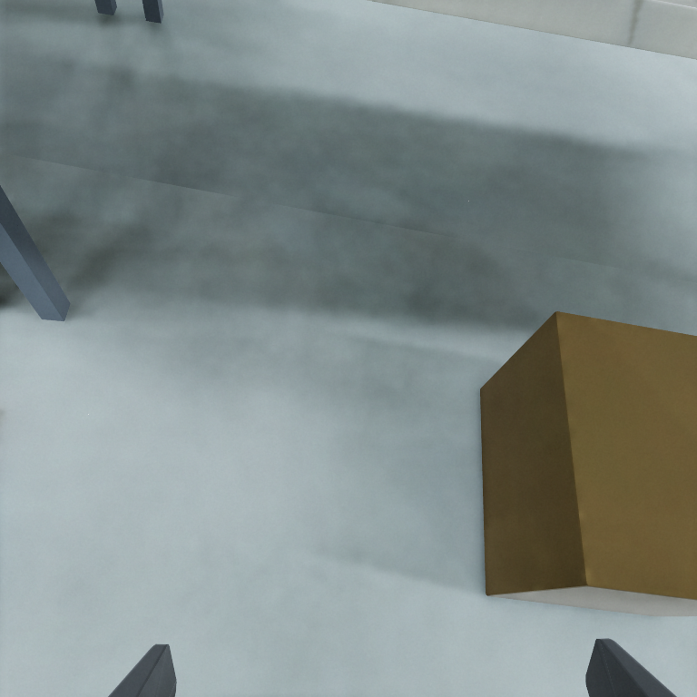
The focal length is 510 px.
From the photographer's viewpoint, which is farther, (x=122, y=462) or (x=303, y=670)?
(x=122, y=462)

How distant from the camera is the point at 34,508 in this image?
775mm

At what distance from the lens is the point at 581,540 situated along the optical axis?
589 millimetres

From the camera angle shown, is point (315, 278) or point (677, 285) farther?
point (677, 285)

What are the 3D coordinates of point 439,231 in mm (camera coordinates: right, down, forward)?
(208, -266, 1166)

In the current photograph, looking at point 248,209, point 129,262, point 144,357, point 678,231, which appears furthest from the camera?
point 678,231

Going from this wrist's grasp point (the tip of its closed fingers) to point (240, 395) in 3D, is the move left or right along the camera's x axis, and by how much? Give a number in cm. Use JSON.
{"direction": "left", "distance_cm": 20.0}

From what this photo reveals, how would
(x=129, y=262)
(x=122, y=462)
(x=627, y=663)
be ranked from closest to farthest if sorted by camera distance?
(x=627, y=663) → (x=122, y=462) → (x=129, y=262)

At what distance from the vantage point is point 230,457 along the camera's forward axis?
85.6 centimetres

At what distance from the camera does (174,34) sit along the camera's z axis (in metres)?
1.341

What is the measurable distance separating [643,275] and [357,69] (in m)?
0.913

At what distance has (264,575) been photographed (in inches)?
30.77

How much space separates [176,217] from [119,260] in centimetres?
15.3

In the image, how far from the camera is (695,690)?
802mm

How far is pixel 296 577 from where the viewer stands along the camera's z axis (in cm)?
78.7

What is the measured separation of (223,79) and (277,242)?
53.0cm

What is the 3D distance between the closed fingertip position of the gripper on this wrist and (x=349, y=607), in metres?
0.747

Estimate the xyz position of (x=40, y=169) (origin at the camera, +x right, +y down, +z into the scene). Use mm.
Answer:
(-646, -376, 1071)

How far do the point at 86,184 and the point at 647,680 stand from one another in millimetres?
1219

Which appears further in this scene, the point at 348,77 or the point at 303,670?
the point at 348,77

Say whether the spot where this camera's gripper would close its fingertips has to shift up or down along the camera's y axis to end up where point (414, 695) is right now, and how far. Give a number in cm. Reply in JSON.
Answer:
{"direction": "down", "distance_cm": 43.6}

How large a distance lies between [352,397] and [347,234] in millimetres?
383

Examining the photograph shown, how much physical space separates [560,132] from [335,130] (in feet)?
2.075

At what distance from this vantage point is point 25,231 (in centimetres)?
75.8

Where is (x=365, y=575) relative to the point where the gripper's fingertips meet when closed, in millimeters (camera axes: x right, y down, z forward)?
(20, 291, 695)

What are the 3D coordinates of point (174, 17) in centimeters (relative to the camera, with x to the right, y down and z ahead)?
(-46.8, -89.0, 137.4)

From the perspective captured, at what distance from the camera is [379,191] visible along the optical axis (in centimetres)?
119.4
